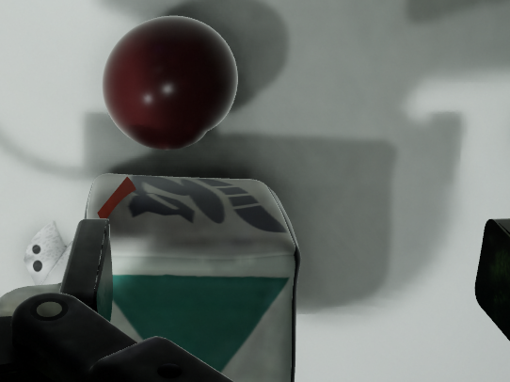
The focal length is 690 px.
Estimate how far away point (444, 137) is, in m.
0.317
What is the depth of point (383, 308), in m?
0.346
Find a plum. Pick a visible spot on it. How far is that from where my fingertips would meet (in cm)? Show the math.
Where the fingertips would meet: pixel (285, 231), depth ~ 17.3 cm
Plum: pixel (192, 73), depth ~ 25.5 cm
Ahead = object depth - fingertip depth = 25.5 - 17.3 = 8.2 cm
Right of the fingertips ~ -2.1 cm
Down from the fingertips ~ -4.9 cm
Total distance = sqrt(ahead**2 + right**2 + down**2) = sqrt(8.2**2 + (-2.1)**2 + (-4.9)**2) = 9.8 cm
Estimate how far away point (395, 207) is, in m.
0.328
